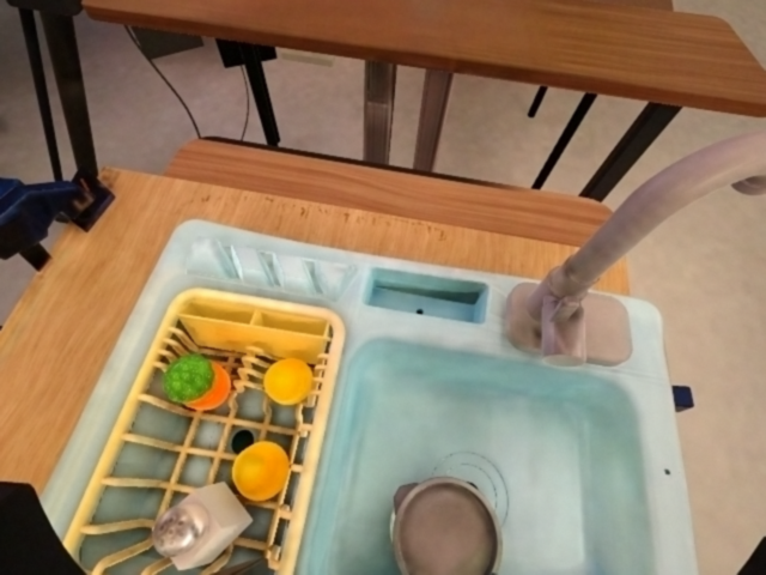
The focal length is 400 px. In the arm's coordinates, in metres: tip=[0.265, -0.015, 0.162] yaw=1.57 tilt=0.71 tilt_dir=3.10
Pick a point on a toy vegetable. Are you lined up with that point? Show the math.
Toy vegetable: pixel (198, 376)
Going straight down, the gripper lands at: (369, 525)
Gap right in the picture ~ -0.119 m
Gap up in the picture ~ 0.083 m
Picture right, in the arm's axes = (cos(yaw), sin(yaw)) = (cos(1.57), sin(1.57)) = (0.001, 1.000)
Picture up, in the arm's axes = (-sin(yaw), cos(yaw)) = (-1.000, 0.001)
Move = gap right * picture right + gap up * picture up = -0.119 * (0.001, 1.000) + 0.083 * (-1.000, 0.001) = (-0.083, -0.119) m
Target = tip + move = (0.265, -0.015) + (-0.083, -0.119) = (0.182, -0.134) m
Distance to move = sqrt((-0.083)**2 + (-0.119)**2) = 0.145 m
Lined up (within 0.02 m)? 0.145 >= 0.02, so no
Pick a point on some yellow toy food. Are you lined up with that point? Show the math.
Yellow toy food: pixel (290, 375)
Going straight down, the gripper lands at: (369, 525)
Gap right in the picture ~ -0.060 m
Gap up in the picture ~ 0.088 m
Picture right, in the arm's axes = (cos(yaw), sin(yaw)) = (cos(1.57), sin(1.57)) = (0.001, 1.000)
Picture up, in the arm's axes = (-sin(yaw), cos(yaw)) = (-1.000, 0.001)
Move = gap right * picture right + gap up * picture up = -0.060 * (0.001, 1.000) + 0.088 * (-1.000, 0.001) = (-0.088, -0.060) m
Target = tip + move = (0.265, -0.015) + (-0.088, -0.060) = (0.177, -0.075) m
Distance to move = sqrt((-0.088)**2 + (-0.060)**2) = 0.107 m
Lined up (within 0.02 m)? 0.107 >= 0.02, so no
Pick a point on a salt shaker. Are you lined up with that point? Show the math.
Salt shaker: pixel (184, 526)
Going straight down, the gripper lands at: (369, 525)
Gap right in the picture ~ -0.099 m
Gap up in the picture ~ 0.001 m
Picture right, in the arm's axes = (cos(yaw), sin(yaw)) = (cos(1.57), sin(1.57)) = (0.001, 1.000)
Picture up, in the arm's axes = (-sin(yaw), cos(yaw)) = (-1.000, 0.001)
Move = gap right * picture right + gap up * picture up = -0.099 * (0.001, 1.000) + 0.001 * (-1.000, 0.001) = (-0.001, -0.099) m
Target = tip + move = (0.265, -0.015) + (-0.001, -0.099) = (0.264, -0.114) m
Distance to move = sqrt((-0.001)**2 + (-0.099)**2) = 0.099 m
Lined up (within 0.02 m)? 0.099 >= 0.02, so no
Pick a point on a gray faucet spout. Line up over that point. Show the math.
Gray faucet spout: pixel (724, 165)
Going straight down, the gripper lands at: (369, 525)
Gap right in the picture ~ 0.133 m
Gap up in the picture ~ 0.154 m
Picture right, in the arm's axes = (cos(yaw), sin(yaw)) = (cos(1.57), sin(1.57)) = (0.001, 1.000)
Picture up, in the arm's axes = (-sin(yaw), cos(yaw)) = (-1.000, 0.001)
Move = gap right * picture right + gap up * picture up = 0.133 * (0.001, 1.000) + 0.154 * (-1.000, 0.001) = (-0.154, 0.133) m
Target = tip + move = (0.265, -0.015) + (-0.154, 0.133) = (0.111, 0.118) m
Distance to move = sqrt((-0.154)**2 + 0.133**2) = 0.203 m
Lined up already (within 0.02 m)? 0.203 >= 0.02, so no
